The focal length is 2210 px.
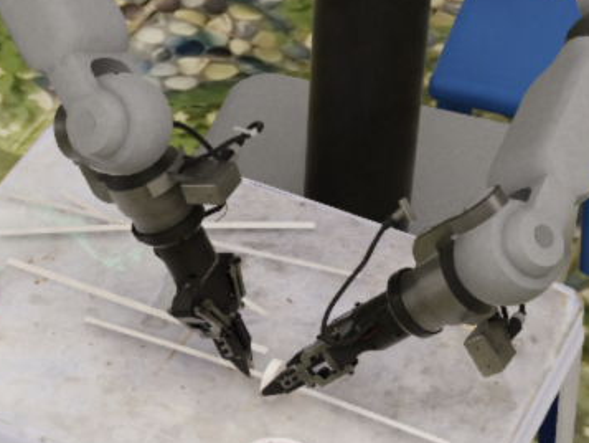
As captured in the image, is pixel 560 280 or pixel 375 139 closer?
pixel 375 139

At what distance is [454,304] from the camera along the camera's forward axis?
2013 millimetres

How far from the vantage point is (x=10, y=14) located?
6.735 feet

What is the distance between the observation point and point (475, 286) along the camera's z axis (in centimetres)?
199.1

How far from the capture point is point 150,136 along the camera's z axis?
2017mm

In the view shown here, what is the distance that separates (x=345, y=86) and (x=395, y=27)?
0.098m

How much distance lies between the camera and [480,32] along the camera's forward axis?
3.015m

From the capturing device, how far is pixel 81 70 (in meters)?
2.019

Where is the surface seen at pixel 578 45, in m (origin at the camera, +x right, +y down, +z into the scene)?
(0.270, -0.167, 2.121)

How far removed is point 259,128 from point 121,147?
137 mm

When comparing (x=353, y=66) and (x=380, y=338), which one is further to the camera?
(x=353, y=66)

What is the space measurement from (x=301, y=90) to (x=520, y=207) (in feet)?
3.121

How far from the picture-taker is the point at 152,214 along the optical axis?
6.750 feet

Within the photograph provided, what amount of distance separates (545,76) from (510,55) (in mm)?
867

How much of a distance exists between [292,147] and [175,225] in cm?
77.0

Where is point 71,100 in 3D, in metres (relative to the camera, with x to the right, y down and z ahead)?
(-0.204, -0.111, 2.023)

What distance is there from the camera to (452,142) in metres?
2.844

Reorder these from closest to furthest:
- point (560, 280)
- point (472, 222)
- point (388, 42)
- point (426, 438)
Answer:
point (472, 222) < point (426, 438) < point (388, 42) < point (560, 280)

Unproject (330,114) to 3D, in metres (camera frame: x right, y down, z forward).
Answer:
(0.041, -0.120, 2.507)

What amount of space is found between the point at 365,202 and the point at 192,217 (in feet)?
1.753

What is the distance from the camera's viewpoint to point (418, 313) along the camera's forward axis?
2039 mm

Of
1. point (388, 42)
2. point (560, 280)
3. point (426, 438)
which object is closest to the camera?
point (426, 438)

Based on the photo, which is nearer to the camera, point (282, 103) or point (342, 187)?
point (342, 187)
